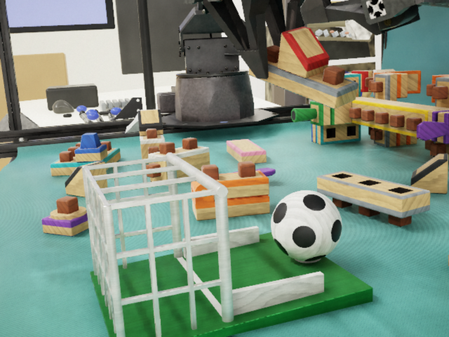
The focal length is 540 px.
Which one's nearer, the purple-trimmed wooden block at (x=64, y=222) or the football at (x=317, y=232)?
The football

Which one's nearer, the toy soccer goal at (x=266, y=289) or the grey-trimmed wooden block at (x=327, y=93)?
The toy soccer goal

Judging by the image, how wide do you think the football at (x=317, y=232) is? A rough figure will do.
About 0.04 m

